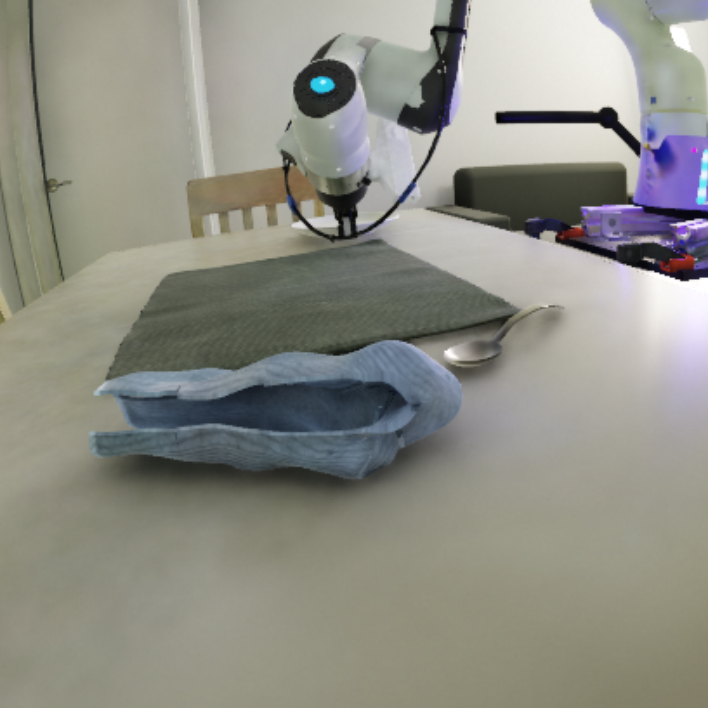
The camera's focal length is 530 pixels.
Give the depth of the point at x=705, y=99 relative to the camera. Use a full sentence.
From the viewpoint of this photo, the point at x=705, y=99 is 57.5 cm away.
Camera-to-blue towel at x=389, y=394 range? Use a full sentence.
The photo places the blue towel at x=389, y=394 at a depth of 23.8 cm.
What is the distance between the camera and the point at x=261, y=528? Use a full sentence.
The camera's distance to the point at x=261, y=528 comes out to 20.1 cm.
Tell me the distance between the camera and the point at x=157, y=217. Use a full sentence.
Seen from the camera, the point at x=157, y=217 lies at a depth of 239.7 cm.
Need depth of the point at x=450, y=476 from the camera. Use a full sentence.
The distance between the lens and the point at x=450, y=476 is 22.2 cm.
